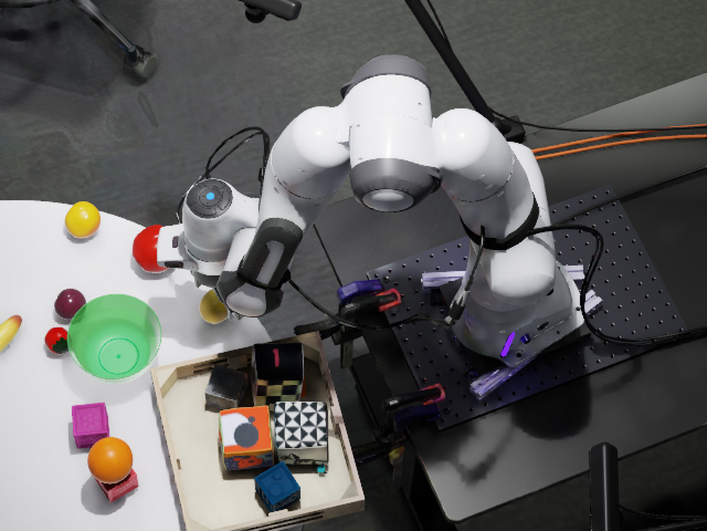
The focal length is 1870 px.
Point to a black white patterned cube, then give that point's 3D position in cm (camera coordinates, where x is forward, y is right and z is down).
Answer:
(305, 429), at (296.3, -7.6, 26.0)

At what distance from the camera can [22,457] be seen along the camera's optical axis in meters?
3.019

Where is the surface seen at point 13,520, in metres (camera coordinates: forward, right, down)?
(2.971, -0.540, 0.405)

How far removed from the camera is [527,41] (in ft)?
14.069

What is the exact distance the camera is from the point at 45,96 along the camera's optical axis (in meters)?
4.195

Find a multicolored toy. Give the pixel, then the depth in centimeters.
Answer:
(240, 451), 294.3 centimeters

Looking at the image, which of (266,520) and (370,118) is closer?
(370,118)

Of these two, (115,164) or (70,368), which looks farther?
(115,164)

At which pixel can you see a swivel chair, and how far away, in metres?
[137,58], 4.153 metres

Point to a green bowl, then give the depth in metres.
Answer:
(99,328), 3.104 metres

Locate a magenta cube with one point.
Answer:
(96, 417)

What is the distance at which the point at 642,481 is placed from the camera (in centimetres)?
381.0

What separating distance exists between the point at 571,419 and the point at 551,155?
49.1 cm

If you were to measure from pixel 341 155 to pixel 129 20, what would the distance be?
1880mm

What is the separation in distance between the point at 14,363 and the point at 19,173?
108.9cm

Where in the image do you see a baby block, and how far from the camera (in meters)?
(277, 377), 2.990 meters

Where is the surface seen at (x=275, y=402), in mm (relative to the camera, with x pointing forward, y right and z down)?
(3041, -127, 222)

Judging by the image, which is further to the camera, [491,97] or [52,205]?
[491,97]

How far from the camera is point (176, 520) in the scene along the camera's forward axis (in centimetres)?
297.7

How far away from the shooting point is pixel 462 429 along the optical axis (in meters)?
3.028

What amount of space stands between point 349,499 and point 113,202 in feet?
4.407

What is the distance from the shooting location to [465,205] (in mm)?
2604

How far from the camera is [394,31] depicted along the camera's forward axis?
4293 mm
